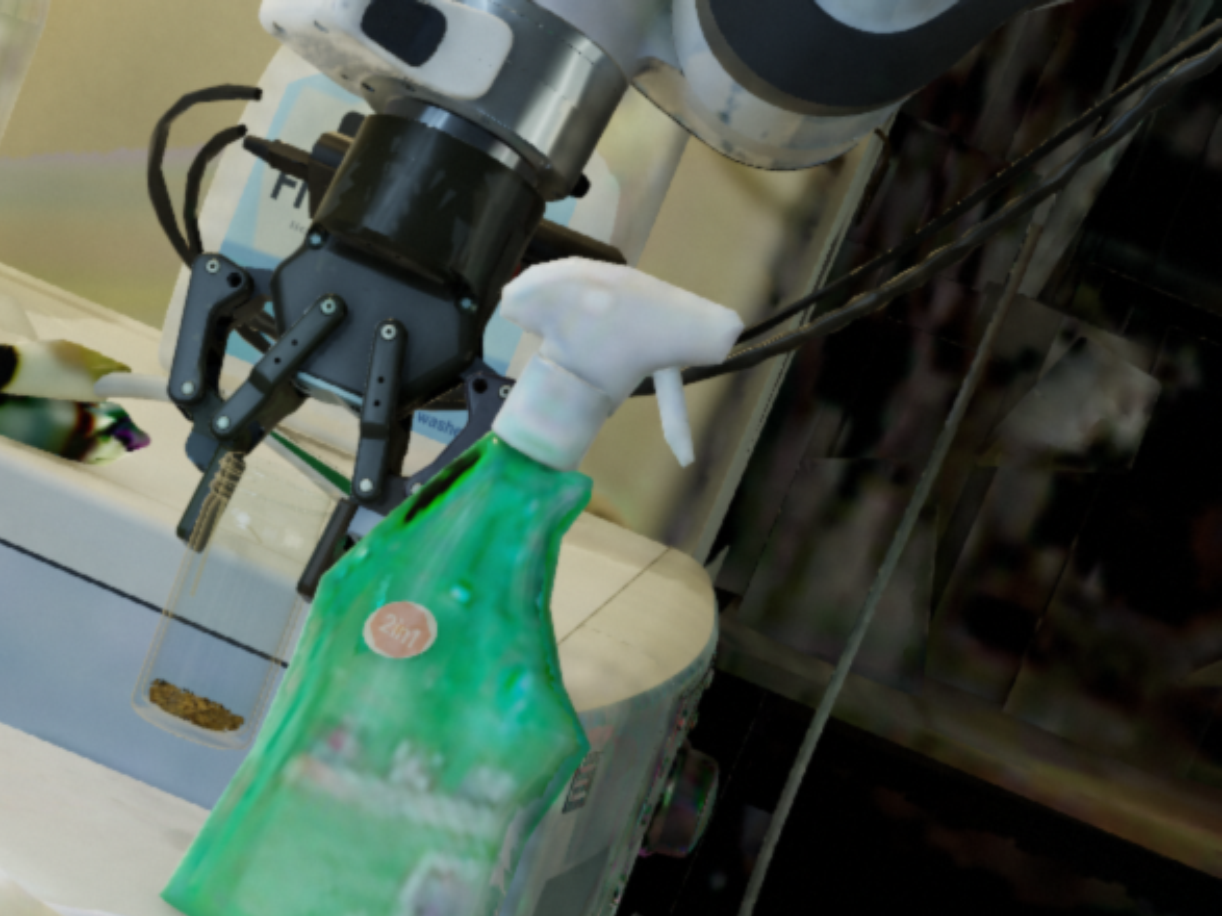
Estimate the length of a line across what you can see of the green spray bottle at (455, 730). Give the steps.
True span: about 10.3 cm
Edge pixels: (293, 649), (563, 784)
Span in pixels = sqrt((563 - 293)^2 + (784 - 649)^2) = 302 px
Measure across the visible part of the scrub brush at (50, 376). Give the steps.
True span: about 4.7 cm
Edge pixels: (25, 445), (65, 339)
Span in pixels = sqrt((65 - 25)^2 + (445 - 339)^2) = 113 px
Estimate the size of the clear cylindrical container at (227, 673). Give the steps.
True span: about 10.9 cm
Edge pixels: (184, 738), (285, 466)
Span in pixels = sqrt((285 - 184)^2 + (738 - 466)^2) = 290 px
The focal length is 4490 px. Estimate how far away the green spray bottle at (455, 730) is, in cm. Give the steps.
Distance = focal length * true span / span in pixels = 4490 * 10.3 / 302 = 153.1 cm
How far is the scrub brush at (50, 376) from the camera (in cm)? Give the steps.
Distance = focal length * true span / span in pixels = 4490 * 4.7 / 113 = 186.8 cm
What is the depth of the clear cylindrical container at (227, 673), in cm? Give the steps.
Distance = focal length * true span / span in pixels = 4490 * 10.9 / 290 = 168.8 cm
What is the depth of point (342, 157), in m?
1.734
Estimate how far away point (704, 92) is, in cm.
164.5
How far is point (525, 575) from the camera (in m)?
1.511
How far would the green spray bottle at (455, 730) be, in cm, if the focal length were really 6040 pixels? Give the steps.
Distance = focal length * true span / span in pixels = 6040 * 10.3 / 302 = 206.0 cm
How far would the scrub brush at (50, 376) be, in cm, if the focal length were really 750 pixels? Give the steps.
Distance = focal length * true span / span in pixels = 750 * 4.7 / 113 = 31.2 cm
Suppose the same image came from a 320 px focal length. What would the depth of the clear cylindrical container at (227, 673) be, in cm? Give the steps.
Distance = focal length * true span / span in pixels = 320 * 10.9 / 290 = 12.0 cm
